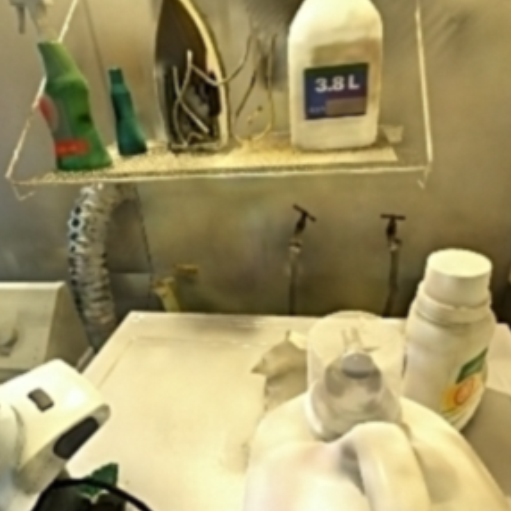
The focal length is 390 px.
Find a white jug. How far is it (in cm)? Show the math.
Location: (318, 41)
Edge pixels: (288, 56), (381, 56)
Apparent size = 381 − 288 = 93 px
True size ≈ 13.8 cm
Distance from the camera = focal length × true size / apparent size = 390 × 13.8 / 93 = 57.9 cm
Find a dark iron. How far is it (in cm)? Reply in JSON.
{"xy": [192, 47], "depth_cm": 64.6}
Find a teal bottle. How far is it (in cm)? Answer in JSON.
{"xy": [124, 106], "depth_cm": 72.6}
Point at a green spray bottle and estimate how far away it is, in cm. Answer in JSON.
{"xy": [70, 113], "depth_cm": 64.5}
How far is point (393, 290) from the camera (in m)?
0.820
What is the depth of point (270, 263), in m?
1.012
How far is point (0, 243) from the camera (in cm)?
116.5
